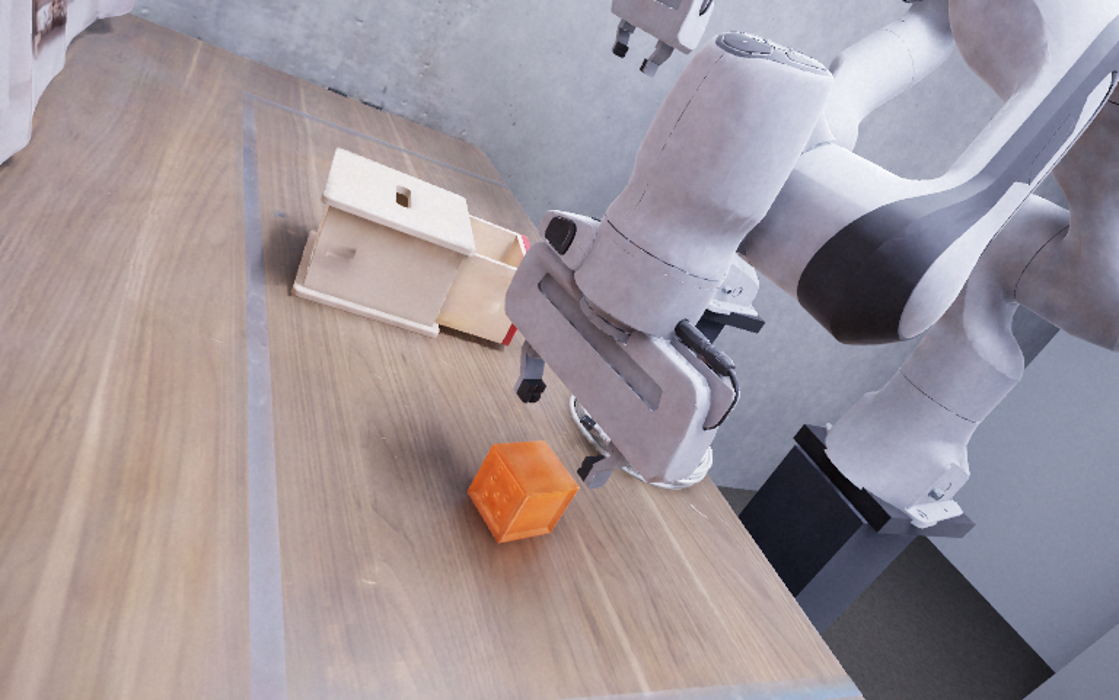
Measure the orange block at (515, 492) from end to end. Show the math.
Physical size ≈ 7.3 cm
Endpoints: (483, 517), (559, 460)
Apparent size = √((559 - 483)² + (517 - 460)²) = 95 px
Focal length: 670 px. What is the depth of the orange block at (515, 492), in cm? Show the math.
Depth = focal length × physical size / apparent size = 670 × 7.3 / 95 = 51.5 cm
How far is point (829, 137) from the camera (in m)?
0.432
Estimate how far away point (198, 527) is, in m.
0.401
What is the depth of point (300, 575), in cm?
40.5
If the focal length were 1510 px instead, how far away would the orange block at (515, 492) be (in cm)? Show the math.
Depth = focal length × physical size / apparent size = 1510 × 7.3 / 95 = 116.0 cm
